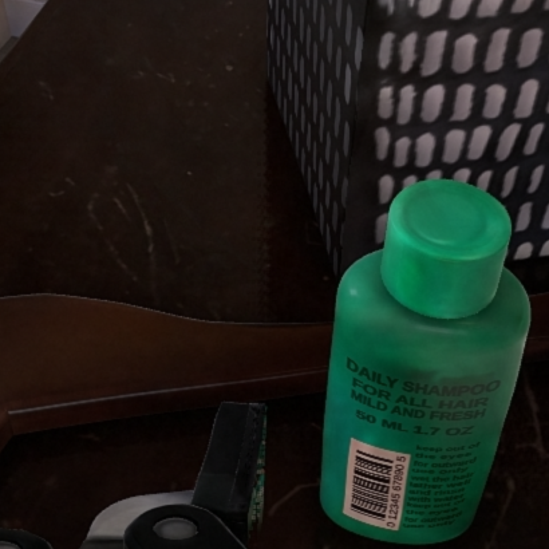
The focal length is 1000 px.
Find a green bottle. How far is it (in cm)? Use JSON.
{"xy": [413, 378], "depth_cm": 19.5}
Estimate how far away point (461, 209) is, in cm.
18.3
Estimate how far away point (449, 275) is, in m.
0.17
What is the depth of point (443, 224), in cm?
18.0
